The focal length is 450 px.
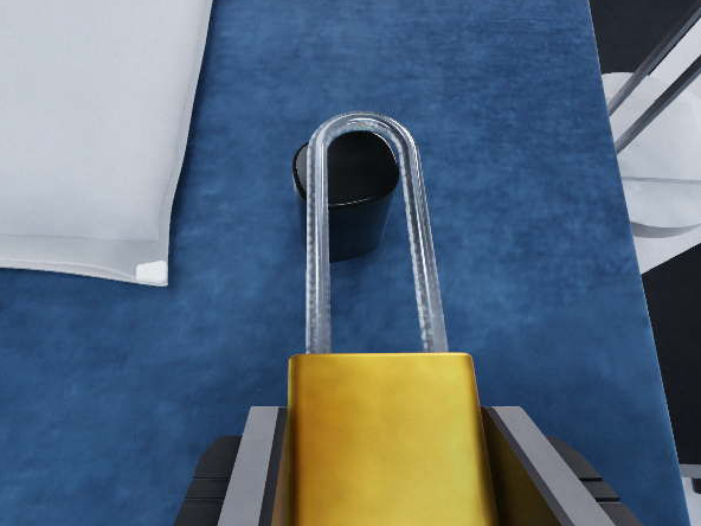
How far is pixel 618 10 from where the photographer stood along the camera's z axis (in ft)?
1.834

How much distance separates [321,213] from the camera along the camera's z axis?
0.342ft

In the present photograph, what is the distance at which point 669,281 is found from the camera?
0.348 metres

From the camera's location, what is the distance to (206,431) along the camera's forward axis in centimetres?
17.0

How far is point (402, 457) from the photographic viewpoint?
77mm

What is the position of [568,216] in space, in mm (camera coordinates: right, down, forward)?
(100, -22, 216)

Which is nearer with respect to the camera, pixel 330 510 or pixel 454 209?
pixel 330 510

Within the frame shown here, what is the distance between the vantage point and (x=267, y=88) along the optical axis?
234 millimetres

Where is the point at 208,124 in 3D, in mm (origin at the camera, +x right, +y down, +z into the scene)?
(-71, -69, 223)

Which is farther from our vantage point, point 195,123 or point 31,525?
point 195,123

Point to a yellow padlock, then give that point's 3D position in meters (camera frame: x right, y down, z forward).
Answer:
(415, 493), at (0.010, 0.038, 0.075)

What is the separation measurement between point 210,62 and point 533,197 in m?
0.179

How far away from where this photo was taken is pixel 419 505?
74 millimetres

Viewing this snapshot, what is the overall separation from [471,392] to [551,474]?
19mm

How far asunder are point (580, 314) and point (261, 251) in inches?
5.48

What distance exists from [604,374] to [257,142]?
183 mm

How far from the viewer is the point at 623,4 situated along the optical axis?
0.552 metres

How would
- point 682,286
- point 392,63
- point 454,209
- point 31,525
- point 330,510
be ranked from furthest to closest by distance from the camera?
point 682,286 > point 392,63 > point 454,209 > point 31,525 > point 330,510
